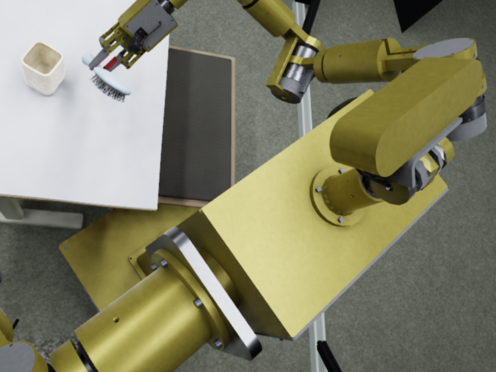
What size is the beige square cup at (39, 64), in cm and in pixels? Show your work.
True span ≈ 12.0 cm
Opposite edges: (23, 54), (62, 80)
Span in the image = √((62 - 23)² + (80 - 54)²) = 47 px
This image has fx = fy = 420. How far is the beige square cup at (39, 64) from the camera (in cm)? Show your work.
Distance = focal length · true span / span in the image = 420 · 12.0 / 47 = 107.2 cm
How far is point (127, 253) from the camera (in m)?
1.392
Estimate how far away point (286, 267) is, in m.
0.445
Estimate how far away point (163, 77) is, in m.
1.178
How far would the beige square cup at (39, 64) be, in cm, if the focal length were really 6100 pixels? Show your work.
Distance = focal length · true span / span in the image = 6100 · 12.0 / 47 = 1557.4 cm
